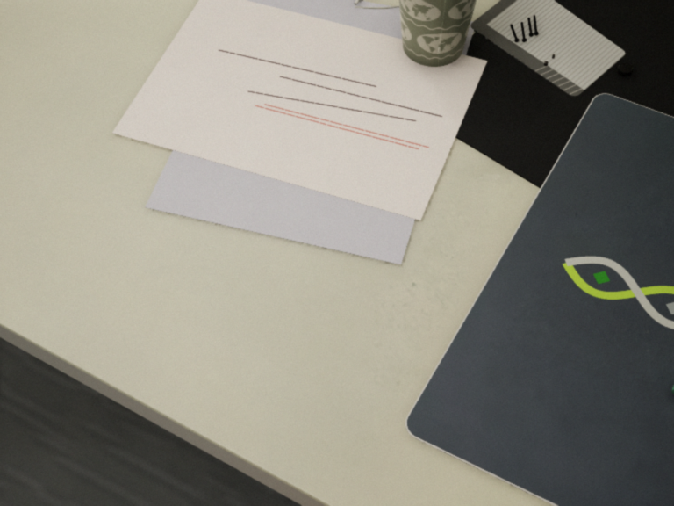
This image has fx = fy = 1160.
<question>Find the depth of the pale lavender paper sheet at (x=296, y=213). Report lengths in metres.</question>
<answer>0.943 meters</answer>
<question>Quick one: depth of the surface at (x=283, y=151)? Report lengths in metres.</question>
<answer>0.982 meters</answer>
<question>What is the direct line distance between the white printed paper sheet at (x=268, y=125) and the grey rectangular panel at (x=576, y=69)? Report lengths in metres.</question>
<answer>0.281 meters</answer>
<question>For my depth test, please say which of the surface at (x=10, y=417) and the surface at (x=234, y=52) is the farther object.</question>
<answer>the surface at (x=10, y=417)</answer>
<question>Could you estimate how much farther the white printed paper sheet at (x=268, y=125) is from the camera than the surface at (x=563, y=343)? Report lengths in metres.</question>
<answer>0.134 meters</answer>
<question>From this vantage point, how far off is the grey rectangular panel at (x=576, y=69)? Report lengths in metres.</question>
<answer>1.037 meters</answer>
<question>In the actual world, the surface at (x=210, y=73) is how far from the pale lavender paper sheet at (x=296, y=213)? Report lengths in metres.</question>
<answer>0.179 meters</answer>
